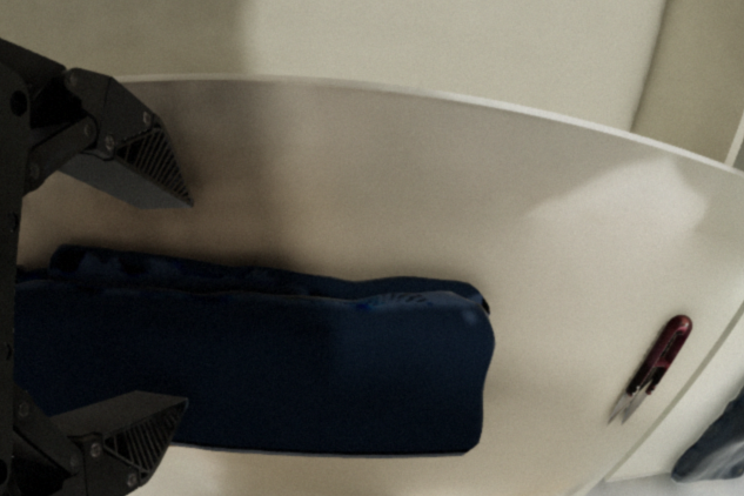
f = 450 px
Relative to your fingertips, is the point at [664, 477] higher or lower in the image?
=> lower
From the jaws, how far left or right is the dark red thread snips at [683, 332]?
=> right by 29.8cm
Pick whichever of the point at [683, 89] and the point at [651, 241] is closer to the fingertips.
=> the point at [651, 241]
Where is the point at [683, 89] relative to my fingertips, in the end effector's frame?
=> right by 33.8cm, up by 16.7cm and forward by 8.8cm
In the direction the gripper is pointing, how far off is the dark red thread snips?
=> ~7.5cm
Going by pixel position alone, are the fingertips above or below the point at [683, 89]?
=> below
